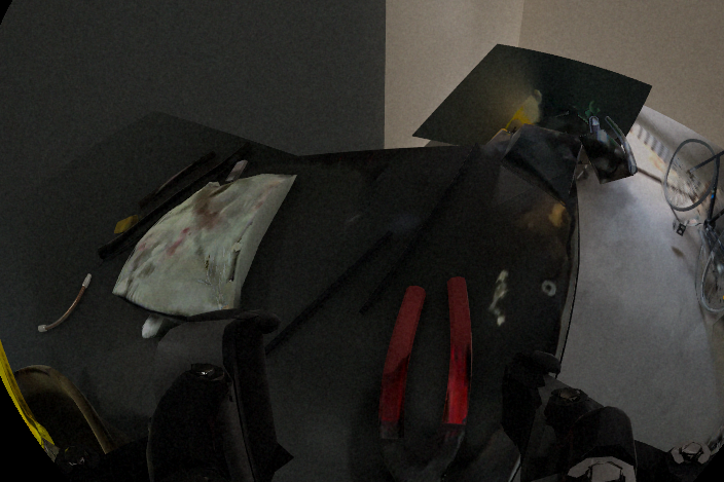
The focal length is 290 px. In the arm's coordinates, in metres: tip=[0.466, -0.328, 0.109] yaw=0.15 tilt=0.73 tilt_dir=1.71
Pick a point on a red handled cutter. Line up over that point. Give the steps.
Red handled cutter: at (409, 456)
Where the gripper would land: (386, 404)
Error right in the image ≈ 0.011 m
Error up in the image ≈ -0.031 m
Image right, in the arm's axes = (cos(yaw), sin(yaw)) = (cos(0.15), sin(0.15)) = (0.989, 0.149)
Image up, in the arm's axes = (-sin(yaw), cos(yaw)) = (-0.149, 0.989)
Move = error right × image right + error up × image up = 0.011 × (0.989, 0.149) + (-0.031) × (-0.149, 0.989) = (0.015, -0.029) m
New position = tip + move = (0.466, -0.328) + (0.015, -0.029) = (0.481, -0.357) m
Length of the move = √(0.015² + (-0.029)²) = 0.033 m
Lined up to begin with (within 0.02 m)? 0.033 ≥ 0.02, so no
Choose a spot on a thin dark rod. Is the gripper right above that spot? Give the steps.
Thin dark rod: at (285, 331)
Where the gripper would land: (386, 404)
Error right in the image ≈ -0.066 m
Error up in the image ≈ 0.045 m
Image right, in the arm's axes = (cos(yaw), sin(yaw)) = (cos(0.15), sin(0.15)) = (0.989, 0.149)
Image up, in the arm's axes = (-sin(yaw), cos(yaw)) = (-0.149, 0.989)
Move = error right × image right + error up × image up = -0.066 × (0.989, 0.149) + 0.045 × (-0.149, 0.989) = (-0.072, 0.035) m
New position = tip + move = (0.466, -0.328) + (-0.072, 0.035) = (0.394, -0.293) m
Length of the move = √((-0.072)² + 0.035²) = 0.080 m
Lined up (within 0.02 m)? 0.080 ≥ 0.02, so no
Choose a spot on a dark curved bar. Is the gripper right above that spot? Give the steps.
Dark curved bar: at (160, 212)
Where the gripper would land: (386, 404)
Error right in the image ≈ -0.239 m
Error up in the image ≈ 0.152 m
Image right, in the arm's axes = (cos(yaw), sin(yaw)) = (cos(0.15), sin(0.15)) = (0.989, 0.149)
Image up, in the arm's axes = (-sin(yaw), cos(yaw)) = (-0.149, 0.989)
Move = error right × image right + error up × image up = -0.239 × (0.989, 0.149) + 0.152 × (-0.149, 0.989) = (-0.259, 0.115) m
New position = tip + move = (0.466, -0.328) + (-0.259, 0.115) = (0.207, -0.213) m
Length of the move = √((-0.259)² + 0.115²) = 0.283 m
Lined up (within 0.02 m)? 0.283 ≥ 0.02, so no
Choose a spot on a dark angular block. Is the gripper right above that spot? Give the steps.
Dark angular block: at (540, 158)
Where the gripper would land: (386, 404)
Error right in the image ≈ 0.174 m
Error up in the image ≈ 0.221 m
Image right, in the arm's axes = (cos(yaw), sin(yaw)) = (cos(0.15), sin(0.15)) = (0.989, 0.149)
Image up, in the arm's axes = (-sin(yaw), cos(yaw)) = (-0.149, 0.989)
Move = error right × image right + error up × image up = 0.174 × (0.989, 0.149) + 0.221 × (-0.149, 0.989) = (0.139, 0.244) m
New position = tip + move = (0.466, -0.328) + (0.139, 0.244) = (0.605, -0.084) m
Length of the move = √(0.139² + 0.244²) = 0.281 m
Lined up (within 0.02 m)? 0.281 ≥ 0.02, so no
